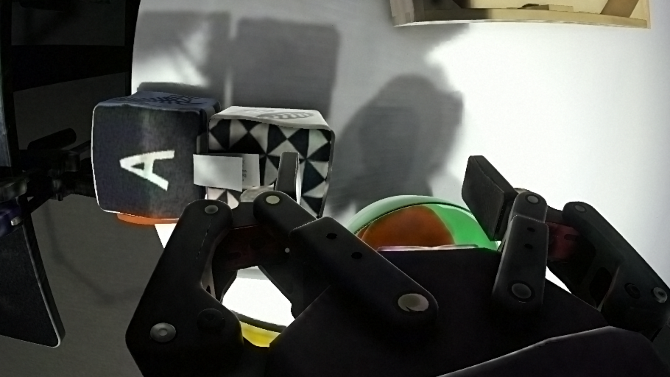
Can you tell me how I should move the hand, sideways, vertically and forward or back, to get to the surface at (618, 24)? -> right by 25.6 centimetres; up by 8.7 centimetres; forward by 13.1 centimetres
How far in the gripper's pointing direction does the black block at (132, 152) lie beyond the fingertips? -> 5.5 centimetres
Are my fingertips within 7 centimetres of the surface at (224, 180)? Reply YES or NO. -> NO
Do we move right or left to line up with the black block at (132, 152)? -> left
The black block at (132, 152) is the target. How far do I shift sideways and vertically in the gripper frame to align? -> left by 14.8 centimetres; down by 1.7 centimetres
